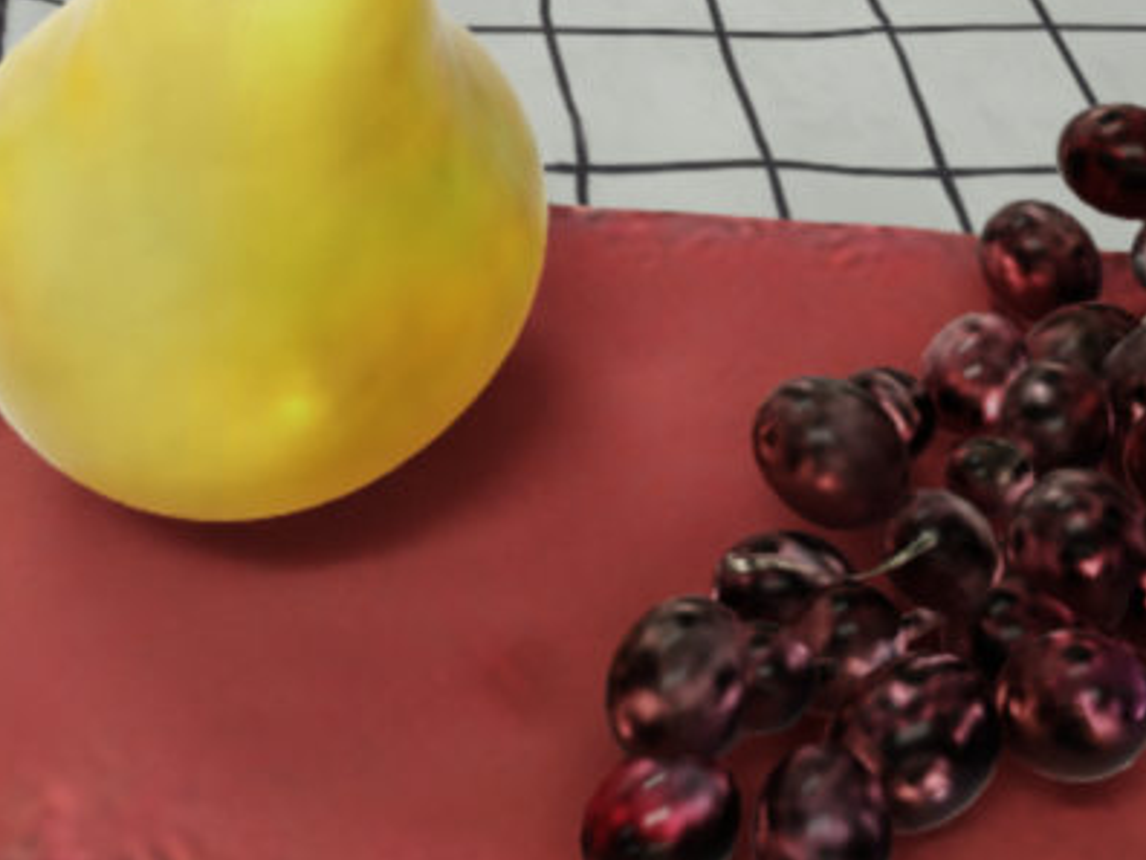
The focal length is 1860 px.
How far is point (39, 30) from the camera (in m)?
0.219
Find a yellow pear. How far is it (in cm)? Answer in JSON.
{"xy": [183, 157], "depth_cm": 19.4}
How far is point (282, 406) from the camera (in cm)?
20.6
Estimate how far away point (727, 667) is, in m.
0.208
